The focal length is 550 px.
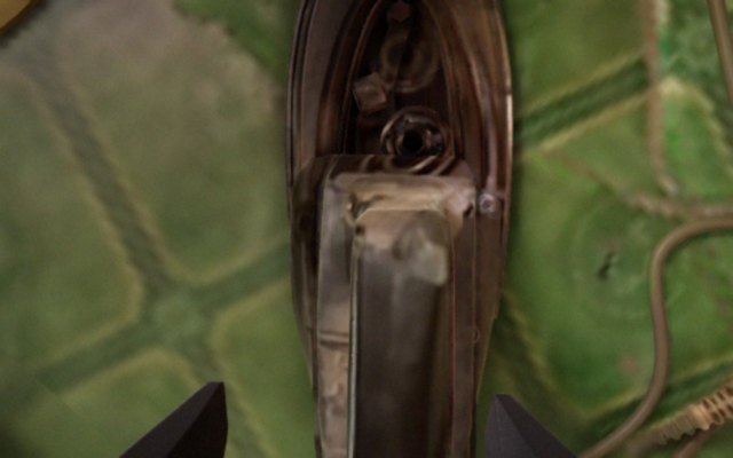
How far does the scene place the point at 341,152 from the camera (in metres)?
0.237

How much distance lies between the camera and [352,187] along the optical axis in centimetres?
20.8

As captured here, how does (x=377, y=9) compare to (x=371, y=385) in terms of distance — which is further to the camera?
(x=377, y=9)

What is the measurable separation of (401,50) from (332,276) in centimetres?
10.3

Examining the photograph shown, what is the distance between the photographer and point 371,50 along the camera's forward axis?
0.244 meters

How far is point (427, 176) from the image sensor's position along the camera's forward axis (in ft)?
0.683

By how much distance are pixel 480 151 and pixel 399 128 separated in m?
0.037

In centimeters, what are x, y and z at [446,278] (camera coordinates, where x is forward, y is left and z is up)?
(14.5, -2.1, -1.3)

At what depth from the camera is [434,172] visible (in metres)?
0.220

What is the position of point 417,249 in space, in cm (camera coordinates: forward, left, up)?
(14.5, -1.3, -0.5)

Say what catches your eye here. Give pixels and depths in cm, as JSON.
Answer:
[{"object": "brown power cord", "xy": [638, 415], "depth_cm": 26.8}]

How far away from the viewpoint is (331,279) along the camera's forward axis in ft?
0.683

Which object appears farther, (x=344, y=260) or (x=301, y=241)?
(x=301, y=241)

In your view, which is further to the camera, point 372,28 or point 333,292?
point 372,28

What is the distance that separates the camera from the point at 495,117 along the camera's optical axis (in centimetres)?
24.6

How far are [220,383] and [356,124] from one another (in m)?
0.157

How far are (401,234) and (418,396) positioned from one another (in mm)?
43

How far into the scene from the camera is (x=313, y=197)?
0.758 ft
